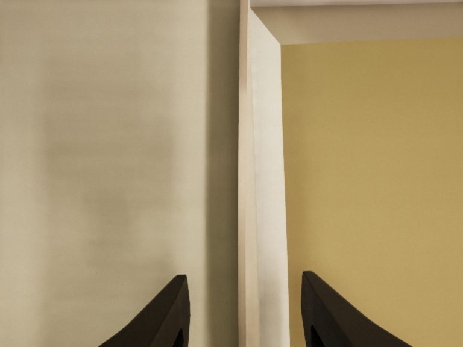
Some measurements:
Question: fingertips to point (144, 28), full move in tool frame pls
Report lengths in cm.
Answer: Left 4 cm, up 7 cm, forward 7 cm.

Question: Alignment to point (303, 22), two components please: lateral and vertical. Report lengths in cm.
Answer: Right 2 cm, up 7 cm.

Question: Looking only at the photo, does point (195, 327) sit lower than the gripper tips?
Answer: Yes.

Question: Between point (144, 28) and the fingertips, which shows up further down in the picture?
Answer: The fingertips.

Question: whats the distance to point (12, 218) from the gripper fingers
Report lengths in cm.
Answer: Roughly 9 cm.

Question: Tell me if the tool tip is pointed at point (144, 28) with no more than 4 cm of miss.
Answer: No.

